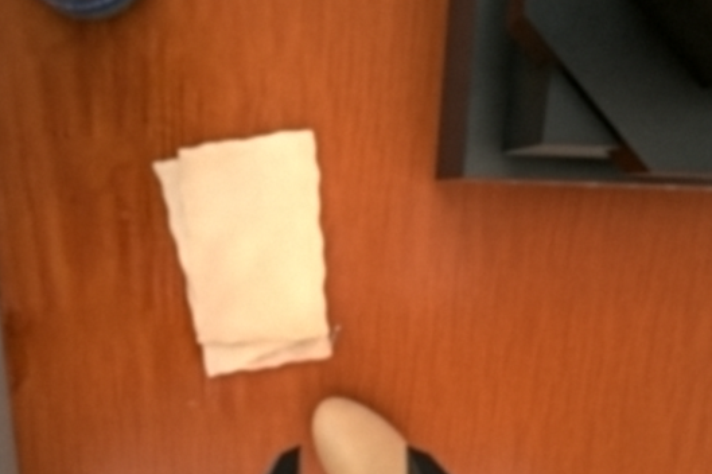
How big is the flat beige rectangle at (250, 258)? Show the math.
Real span ≈ 12.0 cm
Edge pixels: (232, 141), (267, 365)
Span in the image = sqrt((267 - 232)^2 + (365 - 141)^2) = 227 px
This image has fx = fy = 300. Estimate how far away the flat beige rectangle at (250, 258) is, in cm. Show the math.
Distance from the camera = focal length * real span / span in the image = 300 * 12.0 / 227 = 15.9 cm
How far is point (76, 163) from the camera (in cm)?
15.6
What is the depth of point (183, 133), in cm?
15.3
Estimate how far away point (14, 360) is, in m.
0.170
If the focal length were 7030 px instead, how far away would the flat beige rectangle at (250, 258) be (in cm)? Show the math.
Distance from the camera = focal length * real span / span in the image = 7030 * 12.0 / 227 = 371.6 cm
